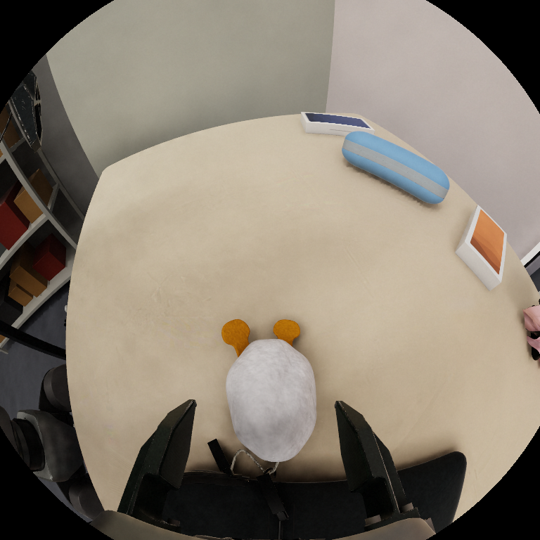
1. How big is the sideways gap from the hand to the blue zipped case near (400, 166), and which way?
Right by 0.206 m.
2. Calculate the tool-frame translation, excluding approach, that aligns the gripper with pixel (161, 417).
Left by 0.097 m; down by 0.072 m.
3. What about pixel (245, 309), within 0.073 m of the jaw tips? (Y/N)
N.
